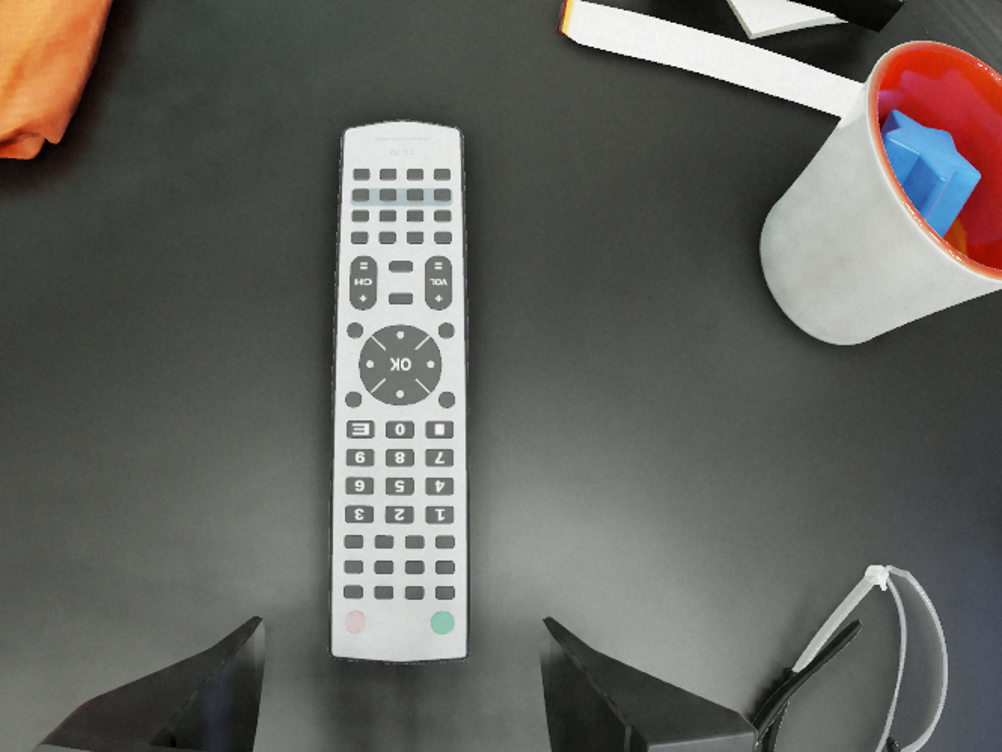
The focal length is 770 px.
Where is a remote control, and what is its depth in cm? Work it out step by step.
Position in the image: (395, 473)
Endpoints: (399, 120), (399, 664)
Apparent span = 664 − 120 = 544 px
Physical span ≈ 20.3 cm
Depth = focal length × physical span ÷ apparent span = 770 × 20.3 ÷ 544 = 28.7 cm
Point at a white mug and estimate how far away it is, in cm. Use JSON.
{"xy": [865, 232], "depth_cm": 22.2}
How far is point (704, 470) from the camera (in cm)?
28.4
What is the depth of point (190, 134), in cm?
32.3
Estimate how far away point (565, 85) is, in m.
0.330
